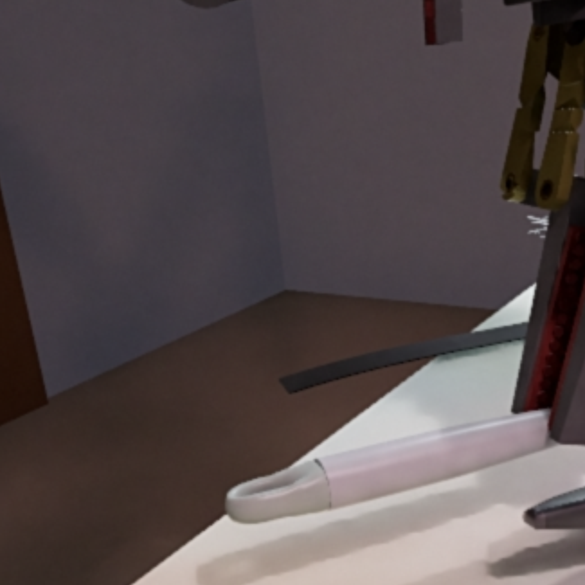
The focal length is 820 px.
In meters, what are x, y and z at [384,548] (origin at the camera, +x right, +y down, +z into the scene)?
(0.026, 0.072, 0.226)

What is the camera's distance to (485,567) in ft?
0.694

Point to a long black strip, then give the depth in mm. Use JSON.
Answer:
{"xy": [398, 353], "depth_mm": 366}

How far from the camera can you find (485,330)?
384 millimetres

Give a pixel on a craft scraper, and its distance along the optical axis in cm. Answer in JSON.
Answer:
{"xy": [384, 465], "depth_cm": 20.4}

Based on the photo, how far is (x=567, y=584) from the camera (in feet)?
0.657

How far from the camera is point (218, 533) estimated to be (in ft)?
0.804

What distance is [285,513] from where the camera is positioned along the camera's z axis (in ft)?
0.647

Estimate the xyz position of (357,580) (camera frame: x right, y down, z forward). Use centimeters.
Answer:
(1.7, 7.6, 21.4)

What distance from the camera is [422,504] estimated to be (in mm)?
246

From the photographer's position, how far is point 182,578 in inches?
8.87

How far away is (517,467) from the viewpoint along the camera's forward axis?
0.853ft
